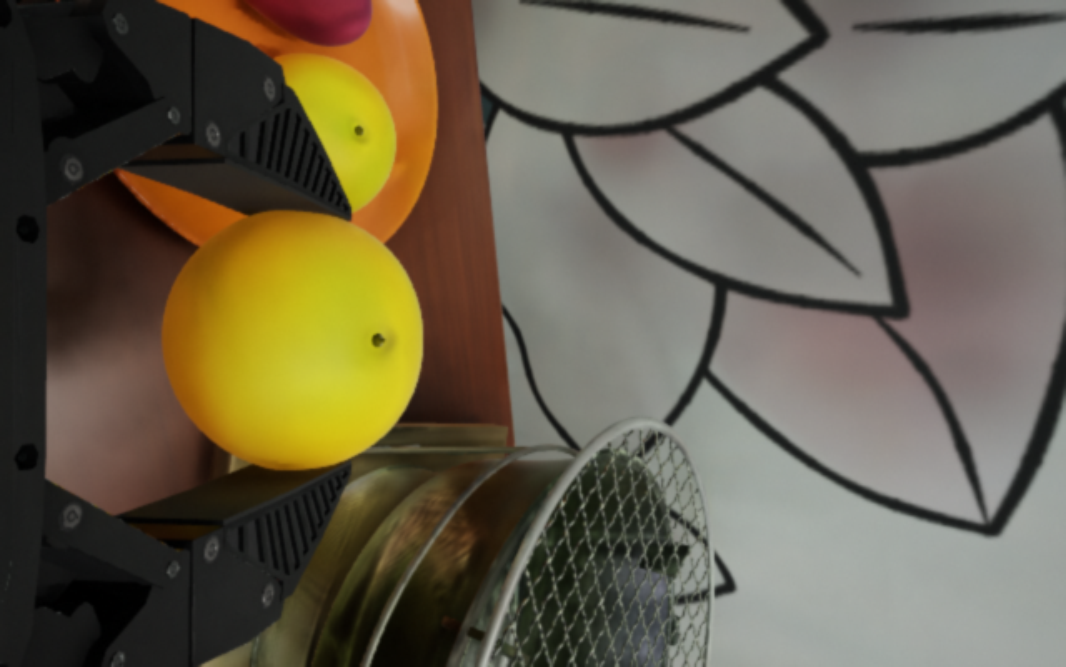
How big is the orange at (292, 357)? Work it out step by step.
Real size ≈ 7.0 cm
Opposite edges: (292, 210), (292, 469)
Apparent size = 469 − 210 = 259 px
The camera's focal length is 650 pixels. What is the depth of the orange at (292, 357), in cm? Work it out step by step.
Distance from the camera = focal length × real size / apparent size = 650 × 7.0 / 259 = 17.6 cm
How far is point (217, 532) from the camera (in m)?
0.129
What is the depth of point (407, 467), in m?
0.376
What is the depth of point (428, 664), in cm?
22.5
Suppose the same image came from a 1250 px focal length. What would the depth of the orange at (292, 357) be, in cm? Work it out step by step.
Distance from the camera = focal length × real size / apparent size = 1250 × 7.0 / 259 = 33.8 cm
